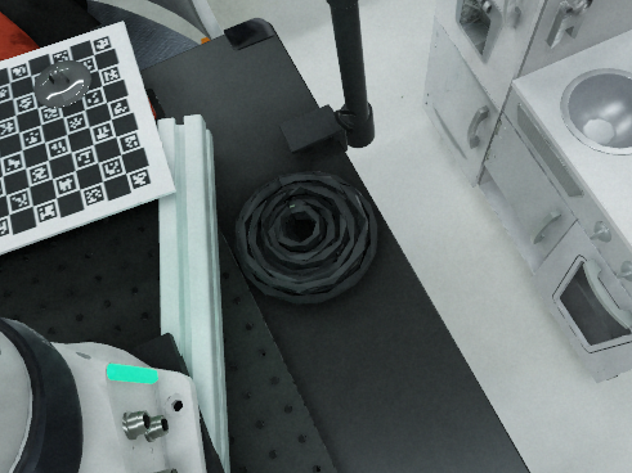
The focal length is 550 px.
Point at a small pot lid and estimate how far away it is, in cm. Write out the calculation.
Location: (76, 79)
Opposite edges: (35, 84), (91, 84)
Span in the image = 91 - 35 = 56 px
Real span: about 5.4 cm
Distance = focal length * real span / span in the image = 550 * 5.4 / 56 = 53.0 cm
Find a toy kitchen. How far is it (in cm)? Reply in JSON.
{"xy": [576, 264], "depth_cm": 98.0}
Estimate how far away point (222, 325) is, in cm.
45.7
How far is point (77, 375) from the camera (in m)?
0.31
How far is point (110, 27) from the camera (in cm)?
52.5
